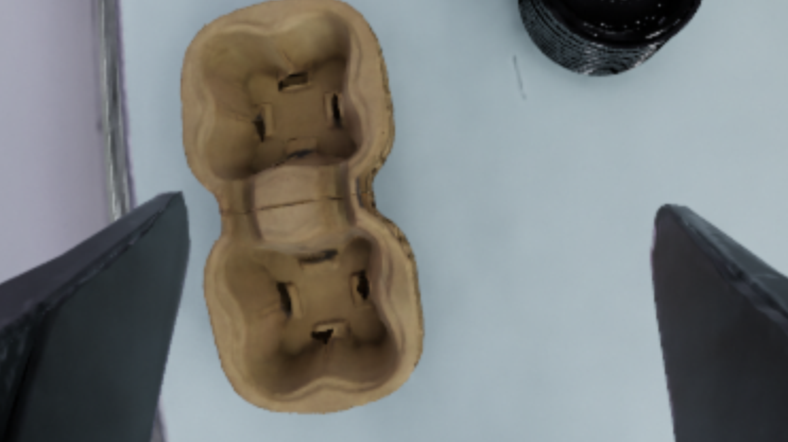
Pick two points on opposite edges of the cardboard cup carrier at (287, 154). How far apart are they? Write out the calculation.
True span ≈ 21.5 cm
Endpoints: (265, 2), (327, 414)
Span in the image = √((327 − 265)² + (414 − 2)²) = 417 px
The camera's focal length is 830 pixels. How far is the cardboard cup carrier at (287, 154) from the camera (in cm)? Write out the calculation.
Depth = focal length × true span / span in the image = 830 × 21.5 / 417 = 42.8 cm
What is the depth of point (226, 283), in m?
0.42
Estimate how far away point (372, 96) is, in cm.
40.8
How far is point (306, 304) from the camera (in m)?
0.45
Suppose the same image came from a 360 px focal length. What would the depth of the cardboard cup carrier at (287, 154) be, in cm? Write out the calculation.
Depth = focal length × true span / span in the image = 360 × 21.5 / 417 = 18.6 cm
